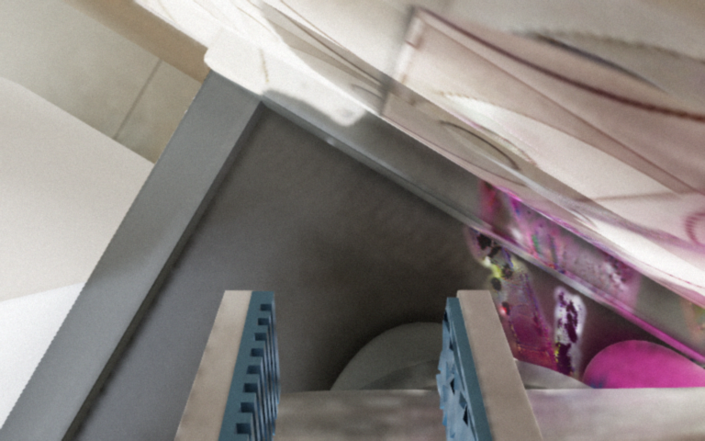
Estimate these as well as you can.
Given the spot at pixel (276, 155) and the spot at pixel (255, 348), the farther one from the lens is the spot at pixel (276, 155).
Looking through the camera, the spot at pixel (522, 373) is about 252 millimetres away.
Between the spot at pixel (240, 324) and the spot at pixel (275, 291), the one more in the foreground is the spot at pixel (240, 324).
The image puts the spot at pixel (341, 248) at a depth of 422 millimetres.
From where the picture was taken, the spot at pixel (175, 393) is about 423 millimetres away.
The direct distance between the spot at pixel (341, 248) and the spot at pixel (276, 155) works out to 72 millimetres.
